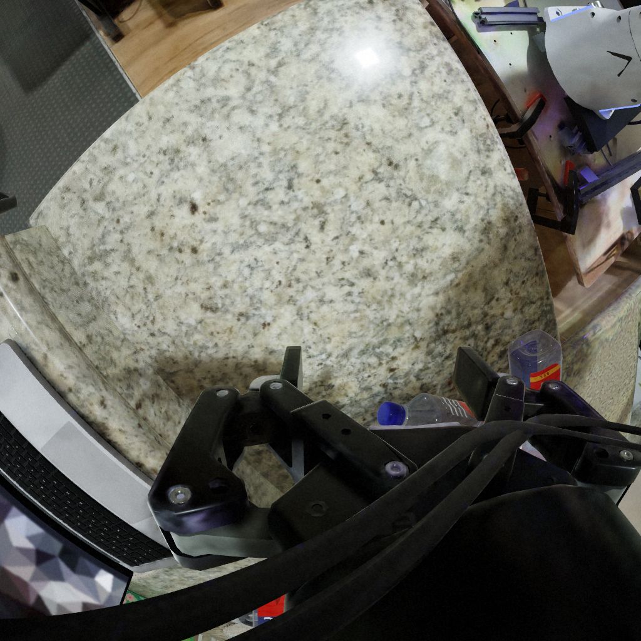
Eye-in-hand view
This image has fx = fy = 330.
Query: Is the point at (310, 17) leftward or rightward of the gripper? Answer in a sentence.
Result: To bring the tool in line with the point at (310, 17), nudge it left.
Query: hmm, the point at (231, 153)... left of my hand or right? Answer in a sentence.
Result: To bring the tool in line with the point at (231, 153), nudge it left.
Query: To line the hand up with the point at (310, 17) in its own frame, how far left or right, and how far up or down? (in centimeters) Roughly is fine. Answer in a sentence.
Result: It's 4 cm left and 28 cm up in the gripper's frame.
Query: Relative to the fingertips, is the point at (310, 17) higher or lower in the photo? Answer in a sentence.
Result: The point at (310, 17) is higher in the photo.
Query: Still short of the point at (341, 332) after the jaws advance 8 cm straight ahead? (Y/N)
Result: Y
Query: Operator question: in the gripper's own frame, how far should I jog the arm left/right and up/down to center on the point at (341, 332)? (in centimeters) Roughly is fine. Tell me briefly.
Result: Move the gripper 1 cm left and 5 cm down.
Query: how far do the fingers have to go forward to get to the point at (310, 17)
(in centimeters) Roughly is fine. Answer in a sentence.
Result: Counting only the direction the gripper points, the point at (310, 17) is ahead of the jaw tips by 15 cm.
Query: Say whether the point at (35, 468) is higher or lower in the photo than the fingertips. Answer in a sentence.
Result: The point at (35, 468) is lower in the photo.
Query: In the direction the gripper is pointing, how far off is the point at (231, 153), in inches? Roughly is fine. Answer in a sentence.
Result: The along-axis distance from the fingertips to the point at (231, 153) works out to 6 in.
